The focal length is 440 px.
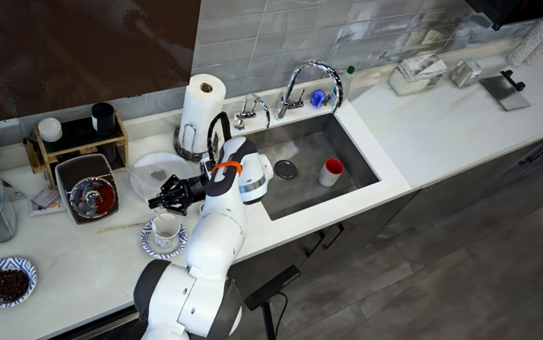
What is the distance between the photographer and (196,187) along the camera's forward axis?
1.220m

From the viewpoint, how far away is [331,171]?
2.057 metres

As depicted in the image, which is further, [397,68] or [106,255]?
[397,68]

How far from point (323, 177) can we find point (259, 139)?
13.26 inches

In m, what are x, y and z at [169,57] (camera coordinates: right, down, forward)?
(-0.233, -0.256, 1.004)

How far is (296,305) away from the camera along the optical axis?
2.401 m

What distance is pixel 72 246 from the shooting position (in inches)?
55.92

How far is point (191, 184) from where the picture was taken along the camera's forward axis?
1.224 meters

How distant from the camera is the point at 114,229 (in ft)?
4.881

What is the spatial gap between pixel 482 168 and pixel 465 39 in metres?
0.710

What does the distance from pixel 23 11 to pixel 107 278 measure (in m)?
0.889

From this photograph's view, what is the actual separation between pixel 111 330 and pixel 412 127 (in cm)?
159.2

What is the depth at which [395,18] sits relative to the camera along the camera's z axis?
6.249ft

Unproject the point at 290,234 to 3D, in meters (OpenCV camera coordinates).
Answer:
(0.073, 0.239, 1.648)

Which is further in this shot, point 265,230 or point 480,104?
point 480,104

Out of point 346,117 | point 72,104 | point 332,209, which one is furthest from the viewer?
point 346,117

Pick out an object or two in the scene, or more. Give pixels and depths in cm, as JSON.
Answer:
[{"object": "box", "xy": [405, 76], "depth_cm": 219.1}, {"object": "white round container", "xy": [48, 127], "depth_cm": 136.8}, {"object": "paper bowl", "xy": [11, 261], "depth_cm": 131.7}]

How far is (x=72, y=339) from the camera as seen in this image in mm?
1320
